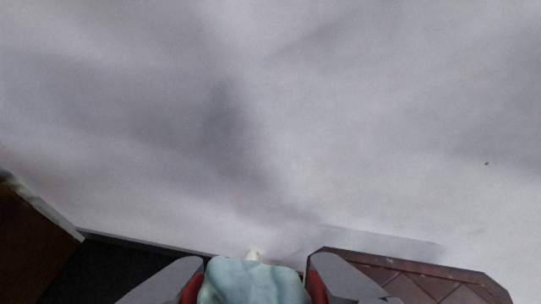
Work out how far pixel <187, 276> is from the camera's viewpoint.
13.9 centimeters.
If you stretched a string from pixel <8, 244> straight to pixel <50, 296>, how long would it be?
27.8 centimeters.
Which is further off, pixel <50, 296> or pixel <8, 244>?
Pixel <50, 296>.
